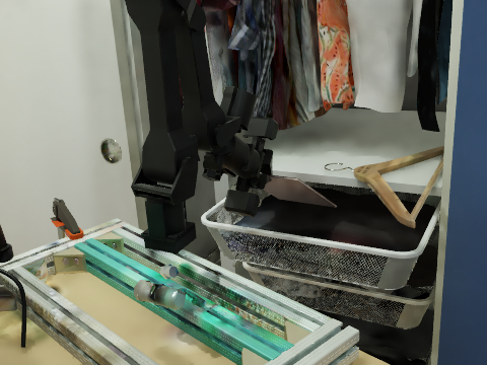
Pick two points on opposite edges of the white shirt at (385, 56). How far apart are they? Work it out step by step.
Actual size: about 10.8 cm
Opposite edges: (351, 56), (405, 56)
Apparent size = 405 - 351 = 54 px
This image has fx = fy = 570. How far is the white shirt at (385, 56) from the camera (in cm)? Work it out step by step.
Distance from the camera = focal length * actual size / apparent size = 570 * 10.8 / 54 = 114.0 cm
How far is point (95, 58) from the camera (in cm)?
128.2
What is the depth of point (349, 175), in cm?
117.8
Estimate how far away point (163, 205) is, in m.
0.86
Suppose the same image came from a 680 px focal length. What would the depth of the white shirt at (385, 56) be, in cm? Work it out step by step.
Distance from the camera = focal length * actual size / apparent size = 680 * 10.8 / 54 = 136.0 cm
